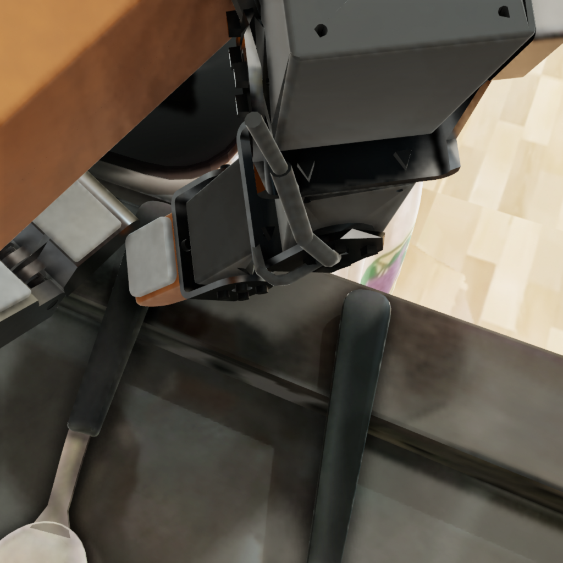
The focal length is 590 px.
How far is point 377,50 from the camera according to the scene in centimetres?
7.1

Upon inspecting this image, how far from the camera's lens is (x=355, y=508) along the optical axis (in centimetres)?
20.7

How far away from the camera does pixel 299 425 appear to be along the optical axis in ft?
0.735

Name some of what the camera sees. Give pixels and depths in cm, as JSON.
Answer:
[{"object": "spoon", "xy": [119, 324], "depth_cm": 21.9}]

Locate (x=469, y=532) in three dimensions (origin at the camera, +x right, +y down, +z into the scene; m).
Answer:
(0.065, 0.087, 0.202)

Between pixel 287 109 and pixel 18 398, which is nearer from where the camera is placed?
pixel 287 109

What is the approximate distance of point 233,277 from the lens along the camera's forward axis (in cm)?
17.2

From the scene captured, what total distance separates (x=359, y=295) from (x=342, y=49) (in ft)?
0.500

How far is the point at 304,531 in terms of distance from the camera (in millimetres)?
204

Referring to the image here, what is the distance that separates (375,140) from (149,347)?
0.157 m

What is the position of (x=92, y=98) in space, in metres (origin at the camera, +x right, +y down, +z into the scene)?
(-0.030, -0.029, 0.092)

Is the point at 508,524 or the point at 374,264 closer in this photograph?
the point at 508,524

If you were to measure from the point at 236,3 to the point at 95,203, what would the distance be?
0.127 metres

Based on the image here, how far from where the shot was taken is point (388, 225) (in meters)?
0.551

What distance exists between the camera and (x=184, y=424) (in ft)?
0.738

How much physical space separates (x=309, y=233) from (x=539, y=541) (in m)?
0.152

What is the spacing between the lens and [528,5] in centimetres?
7.2

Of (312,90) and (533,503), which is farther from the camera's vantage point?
(533,503)
